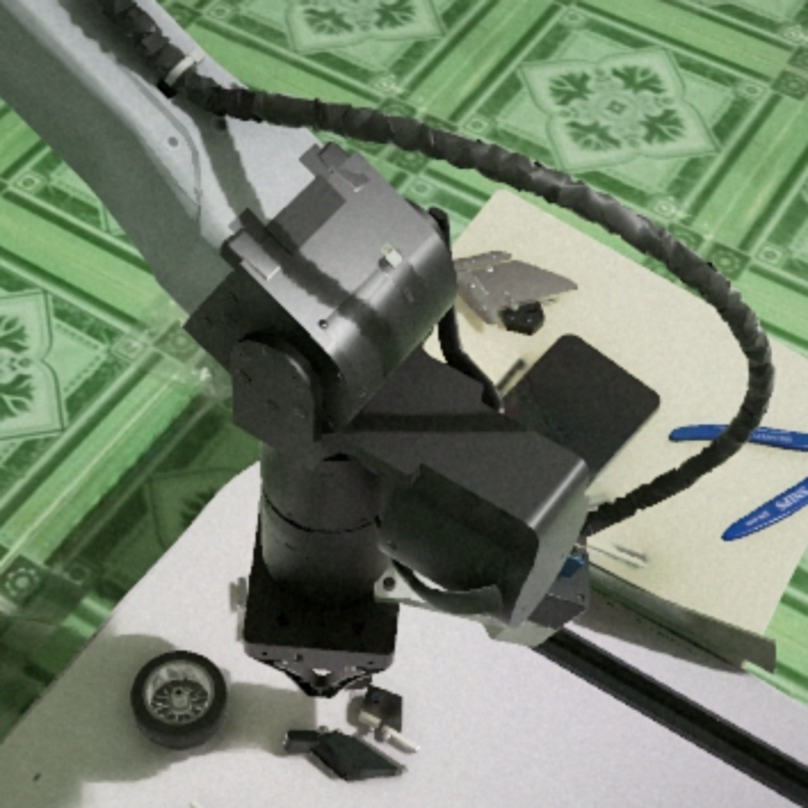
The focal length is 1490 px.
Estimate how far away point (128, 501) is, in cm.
116.6
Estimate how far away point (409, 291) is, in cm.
50.5
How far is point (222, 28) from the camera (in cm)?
151.2
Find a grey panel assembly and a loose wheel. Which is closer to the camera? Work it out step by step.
Grey panel assembly: at (507, 281), depth ≈ 98.1 cm
Loose wheel: at (197, 731), depth ≈ 74.7 cm
Comparison: 74.7 < 98.1
Closer: loose wheel
